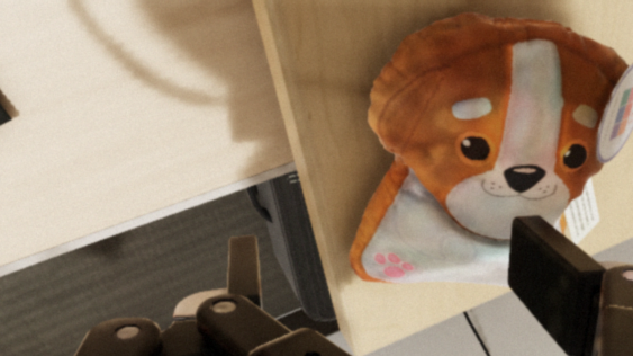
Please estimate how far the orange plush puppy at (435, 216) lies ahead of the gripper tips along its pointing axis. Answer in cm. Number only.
6.1
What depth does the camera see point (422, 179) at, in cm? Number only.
23.0
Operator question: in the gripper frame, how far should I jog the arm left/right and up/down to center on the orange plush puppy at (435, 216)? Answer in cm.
right: 3.6, then down: 1.4
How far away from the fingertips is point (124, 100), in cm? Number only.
17.1
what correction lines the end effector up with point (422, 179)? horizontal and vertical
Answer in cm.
right: 2.9, then up: 0.2
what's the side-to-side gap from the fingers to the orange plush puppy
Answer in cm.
right: 3.6
